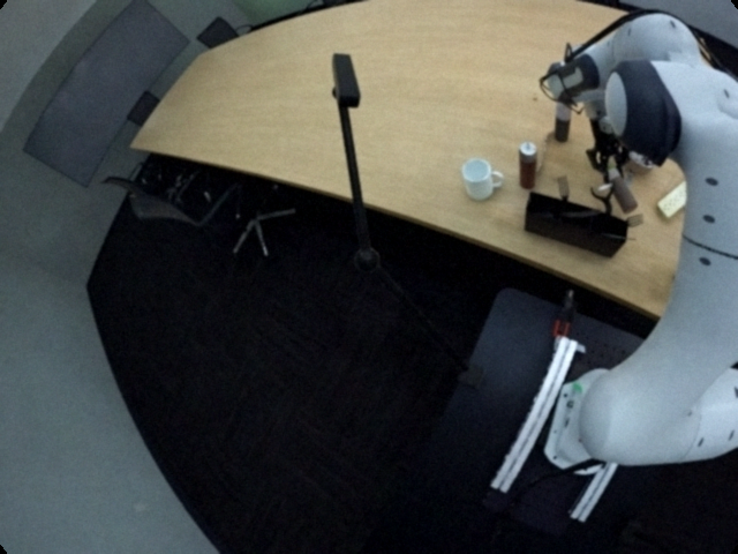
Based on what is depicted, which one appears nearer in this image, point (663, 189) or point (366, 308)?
point (663, 189)

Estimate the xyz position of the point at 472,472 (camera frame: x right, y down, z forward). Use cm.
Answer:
(24.1, 45.7, 60.8)

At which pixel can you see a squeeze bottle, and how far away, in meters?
(626, 206), 0.572 meters

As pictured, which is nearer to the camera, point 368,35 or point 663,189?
point 663,189

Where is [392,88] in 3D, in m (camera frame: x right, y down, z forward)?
(0.096, -0.768, 1.118)

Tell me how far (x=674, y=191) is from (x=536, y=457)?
2.609ft

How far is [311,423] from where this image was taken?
1.600 m

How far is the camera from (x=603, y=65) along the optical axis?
0.292 metres

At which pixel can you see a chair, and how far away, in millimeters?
(245, 196), 1792 millimeters

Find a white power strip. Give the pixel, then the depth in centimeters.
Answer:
(672, 199), 55.0 centimeters

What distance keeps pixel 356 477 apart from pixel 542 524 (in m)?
1.131

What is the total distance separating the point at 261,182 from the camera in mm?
1771

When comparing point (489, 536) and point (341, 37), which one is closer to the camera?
point (489, 536)

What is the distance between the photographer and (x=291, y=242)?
207.4 cm

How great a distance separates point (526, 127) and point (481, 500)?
3.445 feet

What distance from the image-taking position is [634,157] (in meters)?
0.641

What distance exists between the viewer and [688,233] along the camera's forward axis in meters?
0.165

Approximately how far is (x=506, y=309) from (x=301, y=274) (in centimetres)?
146.3

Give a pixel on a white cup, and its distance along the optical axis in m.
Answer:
(476, 177), 0.828 m

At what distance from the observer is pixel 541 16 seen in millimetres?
948

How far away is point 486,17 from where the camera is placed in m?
1.072
